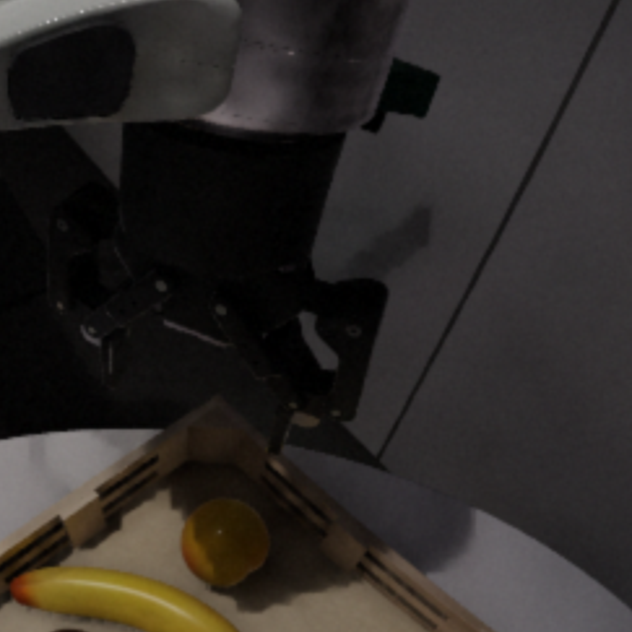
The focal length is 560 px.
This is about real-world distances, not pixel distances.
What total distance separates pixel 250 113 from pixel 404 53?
91.3 cm

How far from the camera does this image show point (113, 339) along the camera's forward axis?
0.829ft

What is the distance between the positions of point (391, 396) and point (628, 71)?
2.784 ft

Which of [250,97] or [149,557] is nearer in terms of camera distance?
[250,97]

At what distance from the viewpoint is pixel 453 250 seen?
994 mm

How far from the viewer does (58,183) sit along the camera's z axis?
1957 mm

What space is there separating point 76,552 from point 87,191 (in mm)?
265

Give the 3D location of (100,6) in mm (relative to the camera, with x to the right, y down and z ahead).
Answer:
(-49, -69, 105)

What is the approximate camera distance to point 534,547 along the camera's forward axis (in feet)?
1.440

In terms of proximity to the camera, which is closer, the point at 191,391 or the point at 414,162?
the point at 414,162

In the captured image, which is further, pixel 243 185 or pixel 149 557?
pixel 149 557

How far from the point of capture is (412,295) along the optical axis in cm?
110.6

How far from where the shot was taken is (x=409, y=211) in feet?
3.414

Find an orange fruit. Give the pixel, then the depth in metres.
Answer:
[224,534], 0.334 metres

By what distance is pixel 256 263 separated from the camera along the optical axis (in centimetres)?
17.9

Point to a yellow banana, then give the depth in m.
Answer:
(63, 596), 0.300 m

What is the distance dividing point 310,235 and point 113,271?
1.613 metres

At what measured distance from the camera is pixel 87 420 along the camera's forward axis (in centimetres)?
127.3

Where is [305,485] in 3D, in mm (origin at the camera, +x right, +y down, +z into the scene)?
(-9, 119, 383)
